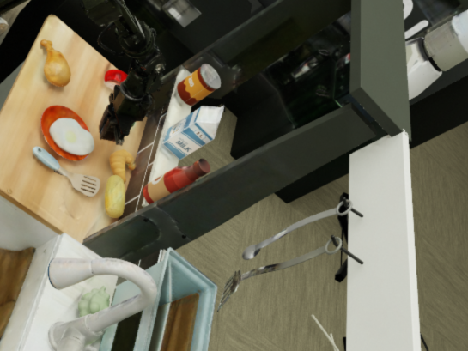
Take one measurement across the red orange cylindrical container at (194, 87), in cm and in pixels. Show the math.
Actual span ≈ 7.0 cm
Endpoints: (180, 97), (217, 72)
Span in pixels = √((217 − 180)² + (97 − 72)²) = 45 px
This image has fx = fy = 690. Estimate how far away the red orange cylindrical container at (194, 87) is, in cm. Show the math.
Depth = focal length × actual span ÷ span in pixels = 690 × 7.0 ÷ 45 = 107.3 cm
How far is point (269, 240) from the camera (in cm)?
77.4
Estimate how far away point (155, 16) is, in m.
1.454
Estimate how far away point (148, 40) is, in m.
0.894
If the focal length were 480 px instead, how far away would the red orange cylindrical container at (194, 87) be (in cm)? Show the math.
Depth = focal length × actual span ÷ span in pixels = 480 × 7.0 ÷ 45 = 74.7 cm
